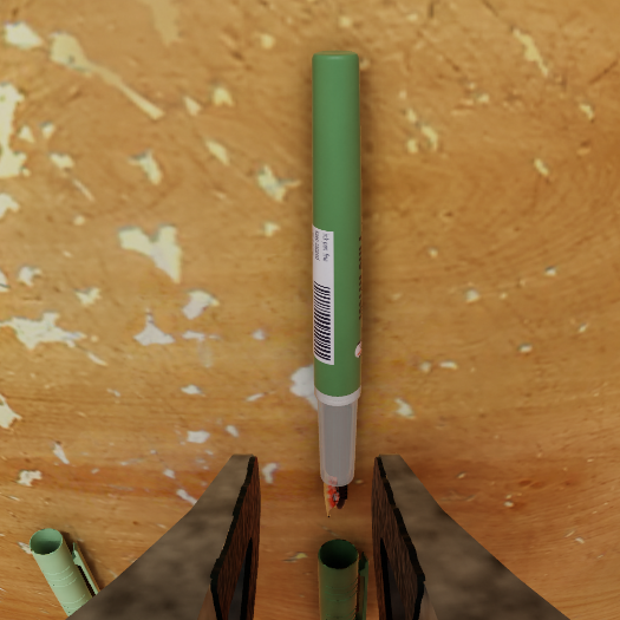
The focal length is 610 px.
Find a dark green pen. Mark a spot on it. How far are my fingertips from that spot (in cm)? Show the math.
Where the fingertips would meet: pixel (316, 473), depth: about 12.9 cm
Dark green pen: pixel (344, 343), depth: about 13.6 cm
Ahead = object depth - fingertip depth = 13.6 - 12.9 = 0.7 cm
Right of the fingertips: about 0.6 cm
Down from the fingertips: about -2.9 cm
Distance = sqrt(ahead^2 + right^2 + down^2) = sqrt(0.7^2 + 0.6^2 + (-2.9)^2) = 3.0 cm
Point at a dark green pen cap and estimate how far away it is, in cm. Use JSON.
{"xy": [341, 601], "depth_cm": 17.9}
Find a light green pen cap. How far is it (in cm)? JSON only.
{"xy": [65, 569], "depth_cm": 18.1}
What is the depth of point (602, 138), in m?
0.13
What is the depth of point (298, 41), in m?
0.12
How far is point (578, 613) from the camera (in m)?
0.21
